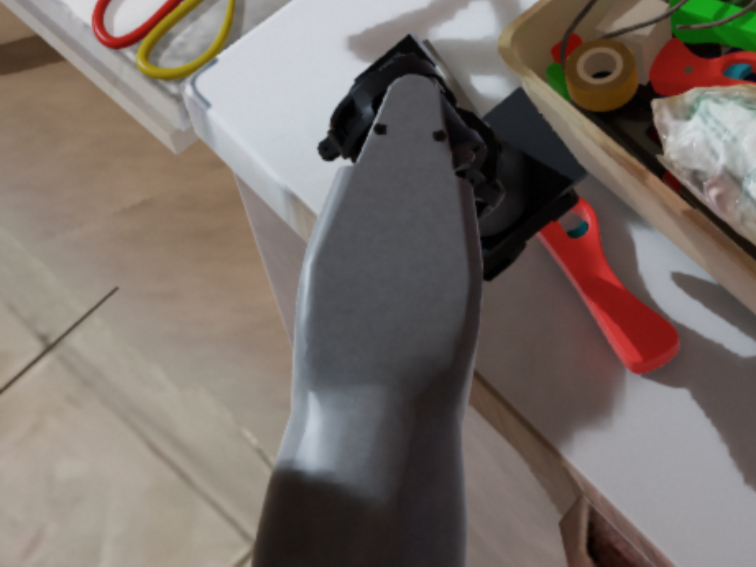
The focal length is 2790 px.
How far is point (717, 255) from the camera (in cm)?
163.0
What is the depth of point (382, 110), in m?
1.411
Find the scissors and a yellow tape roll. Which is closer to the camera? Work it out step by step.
Scissors: pixel (160, 28), depth ≈ 185.8 cm
Yellow tape roll: pixel (579, 81), depth ≈ 166.7 cm
Comparison: 166.7 < 185.8
Closer to the camera: yellow tape roll
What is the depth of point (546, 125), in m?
1.563
